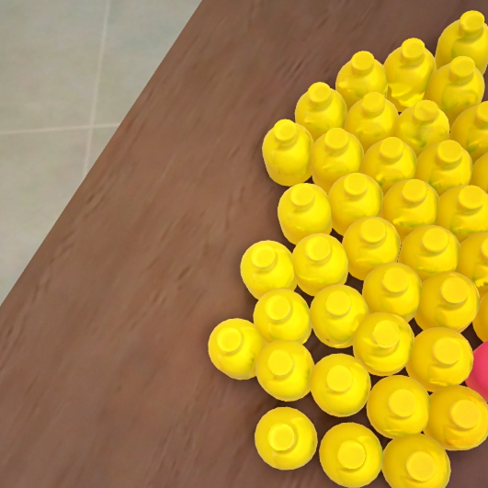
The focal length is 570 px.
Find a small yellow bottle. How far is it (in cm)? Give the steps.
Position in the image: (464, 416)
Opposite edges: (452, 450), (465, 386)
Apparent span = √((465 - 452)² + (450 - 386)²) = 65 px
True span ≈ 2.8 cm
Depth = focal length · true span / apparent span = 570 · 2.8 / 65 = 24.6 cm
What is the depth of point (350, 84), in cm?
29.7
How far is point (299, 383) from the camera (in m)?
0.26
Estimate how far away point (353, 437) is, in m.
0.24
